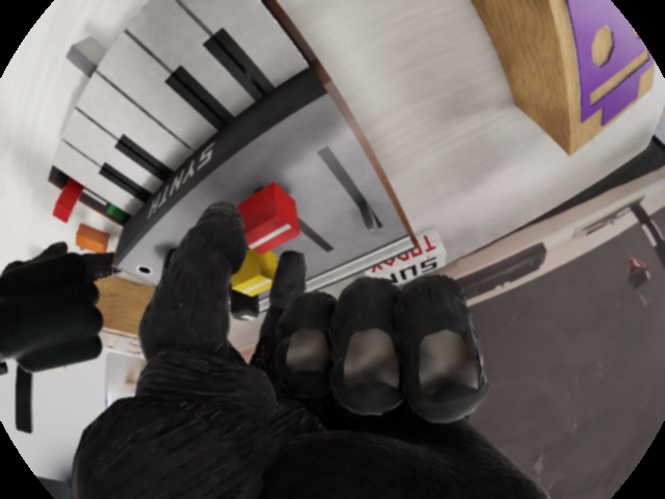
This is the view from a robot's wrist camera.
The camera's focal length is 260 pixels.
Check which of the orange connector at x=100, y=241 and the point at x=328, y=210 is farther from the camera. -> the orange connector at x=100, y=241
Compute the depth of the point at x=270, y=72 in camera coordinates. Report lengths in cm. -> 9.8 centimeters
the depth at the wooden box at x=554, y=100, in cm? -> 10.9 centimeters
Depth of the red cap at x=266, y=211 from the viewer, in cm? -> 10.8 centimeters
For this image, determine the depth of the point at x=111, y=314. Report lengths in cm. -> 24.9 centimeters
